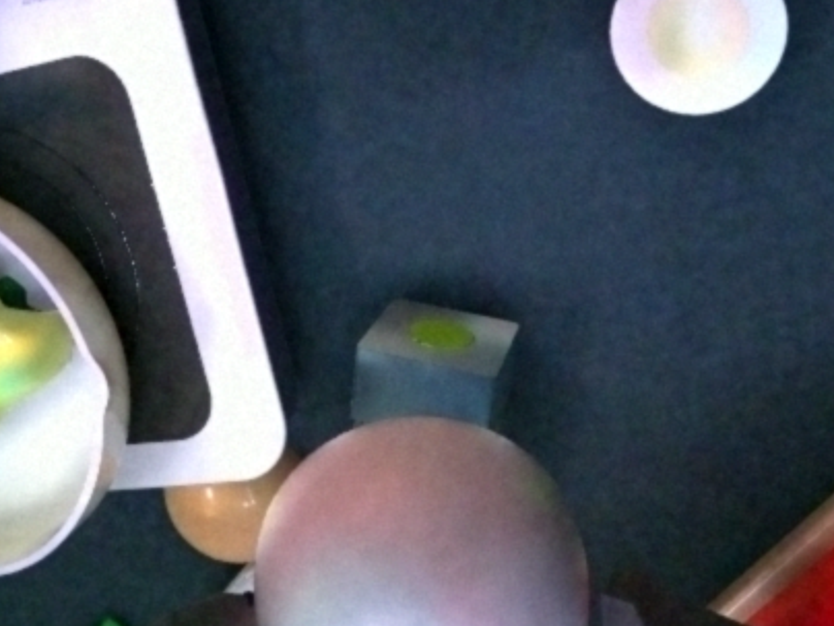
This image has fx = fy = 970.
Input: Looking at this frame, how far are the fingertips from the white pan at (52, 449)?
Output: 208 mm
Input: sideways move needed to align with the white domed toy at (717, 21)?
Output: right by 74 mm
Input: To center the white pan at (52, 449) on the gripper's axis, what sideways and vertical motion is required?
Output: left by 103 mm, then down by 62 mm
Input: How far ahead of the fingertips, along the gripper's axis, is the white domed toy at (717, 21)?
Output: 123 mm
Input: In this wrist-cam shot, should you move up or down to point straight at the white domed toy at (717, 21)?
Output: up
